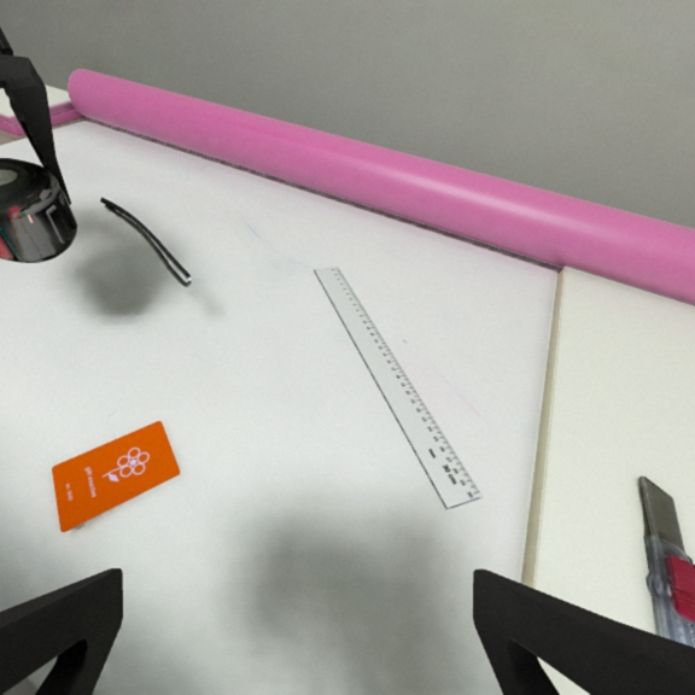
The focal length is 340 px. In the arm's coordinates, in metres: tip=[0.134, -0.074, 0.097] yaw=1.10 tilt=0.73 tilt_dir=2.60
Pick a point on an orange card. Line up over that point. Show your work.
Orange card: at (134, 473)
Where the gripper would land: (282, 618)
Error right in the image: about -0.120 m
Error up in the image: about 0.090 m
Image right, in the arm's axes = (cos(yaw), sin(yaw)) = (cos(1.10), sin(1.10)) = (0.454, 0.891)
Image up, in the arm's axes = (-sin(yaw), cos(yaw)) = (-0.891, 0.454)
Move = error right * image right + error up * image up = -0.120 * (0.454, 0.891) + 0.090 * (-0.891, 0.454) = (-0.135, -0.066) m
New position = tip + move = (0.134, -0.074) + (-0.135, -0.066) = (-0.001, -0.140) m
Length of the move = sqrt((-0.135)^2 + (-0.066)^2) = 0.150 m
Already lined up (within 0.02 m)? 0.150 >= 0.02, so no
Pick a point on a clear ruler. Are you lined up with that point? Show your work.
Clear ruler: at (441, 469)
Where the gripper would land: (282, 618)
Error right in the image: about 0.130 m
Error up in the image: about 0.098 m
Image right, in the arm's axes = (cos(yaw), sin(yaw)) = (cos(1.10), sin(1.10)) = (0.454, 0.891)
Image up, in the arm's axes = (-sin(yaw), cos(yaw)) = (-0.891, 0.454)
Move = error right * image right + error up * image up = 0.130 * (0.454, 0.891) + 0.098 * (-0.891, 0.454) = (-0.028, 0.160) m
New position = tip + move = (0.134, -0.074) + (-0.028, 0.160) = (0.106, 0.086) m
Length of the move = sqrt((-0.028)^2 + 0.160^2) = 0.162 m
Lined up (within 0.02 m)? 0.162 >= 0.02, so no
